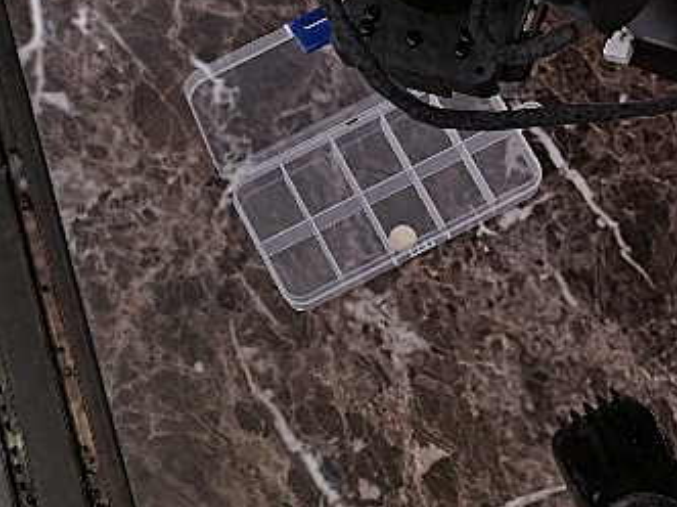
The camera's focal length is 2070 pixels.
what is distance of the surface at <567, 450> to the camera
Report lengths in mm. 701 millimetres from the camera.
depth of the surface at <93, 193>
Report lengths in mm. 941 millimetres, roughly.
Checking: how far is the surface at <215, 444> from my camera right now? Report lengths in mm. The camera is 899 millimetres from the surface at <215, 444>.
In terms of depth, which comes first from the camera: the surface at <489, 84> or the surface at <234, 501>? the surface at <489, 84>
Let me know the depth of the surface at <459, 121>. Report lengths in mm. The camera is 638 millimetres from the surface at <459, 121>.
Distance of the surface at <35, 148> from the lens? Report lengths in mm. The surface at <35, 148> sits about 949 millimetres away.
